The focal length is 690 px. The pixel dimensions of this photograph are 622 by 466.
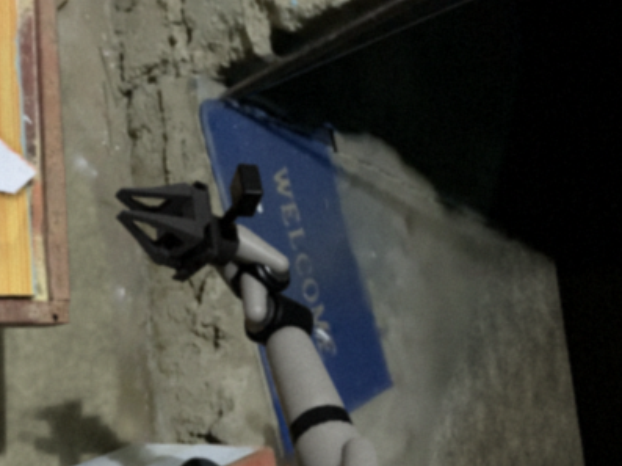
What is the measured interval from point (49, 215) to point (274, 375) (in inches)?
13.92

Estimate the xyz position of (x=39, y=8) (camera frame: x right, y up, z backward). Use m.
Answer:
(-0.354, 0.293, -0.890)

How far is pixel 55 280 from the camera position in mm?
825

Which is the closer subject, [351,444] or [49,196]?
[351,444]

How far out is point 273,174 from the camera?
175.5 cm

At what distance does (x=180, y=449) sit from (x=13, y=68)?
2.876ft

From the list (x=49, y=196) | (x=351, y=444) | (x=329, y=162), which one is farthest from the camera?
(x=329, y=162)

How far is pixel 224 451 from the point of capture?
52.35 inches

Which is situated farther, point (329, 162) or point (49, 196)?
point (329, 162)

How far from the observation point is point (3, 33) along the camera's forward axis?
32.93 inches

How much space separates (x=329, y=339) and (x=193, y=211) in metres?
1.133

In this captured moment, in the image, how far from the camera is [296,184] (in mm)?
1829

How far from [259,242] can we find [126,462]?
80.8 centimetres

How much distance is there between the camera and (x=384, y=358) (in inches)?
79.58

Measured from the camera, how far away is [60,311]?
2.703 feet

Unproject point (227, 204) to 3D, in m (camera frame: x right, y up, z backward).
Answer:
(-0.193, 0.065, -1.598)

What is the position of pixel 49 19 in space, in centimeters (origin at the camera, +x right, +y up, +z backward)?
(-34.5, 28.1, -89.8)

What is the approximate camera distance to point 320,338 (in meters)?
1.785

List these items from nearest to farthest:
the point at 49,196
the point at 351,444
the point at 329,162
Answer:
the point at 351,444
the point at 49,196
the point at 329,162

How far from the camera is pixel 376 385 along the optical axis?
1.957m

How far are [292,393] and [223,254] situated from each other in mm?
178

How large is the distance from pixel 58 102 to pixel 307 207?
1.024 metres
